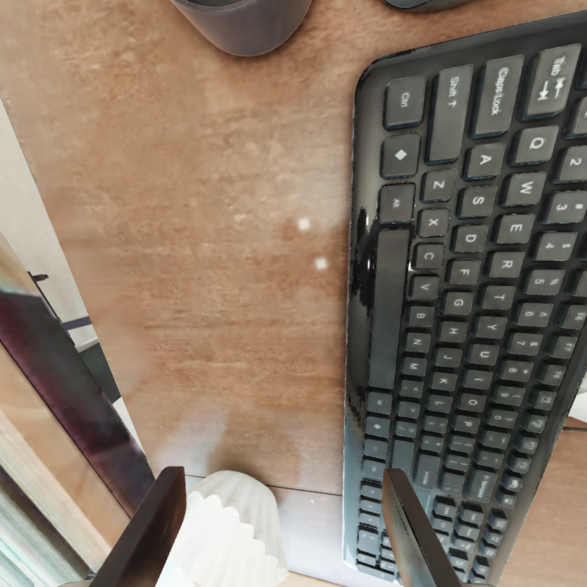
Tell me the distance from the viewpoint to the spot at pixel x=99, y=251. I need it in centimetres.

18 cm

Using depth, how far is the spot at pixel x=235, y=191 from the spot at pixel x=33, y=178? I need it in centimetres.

17 cm

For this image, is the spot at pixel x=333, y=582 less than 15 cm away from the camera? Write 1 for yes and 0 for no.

0

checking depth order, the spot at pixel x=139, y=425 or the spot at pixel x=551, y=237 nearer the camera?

the spot at pixel x=551, y=237

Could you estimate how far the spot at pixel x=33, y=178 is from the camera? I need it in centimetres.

17 cm

